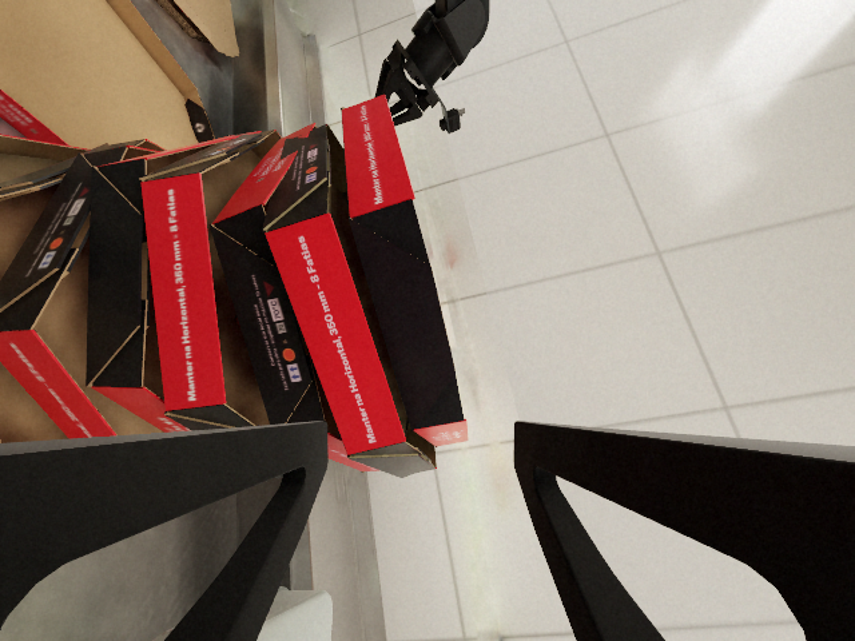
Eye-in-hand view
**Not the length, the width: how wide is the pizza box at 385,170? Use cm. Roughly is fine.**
4 cm

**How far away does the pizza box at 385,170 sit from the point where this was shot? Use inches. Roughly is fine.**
7 in

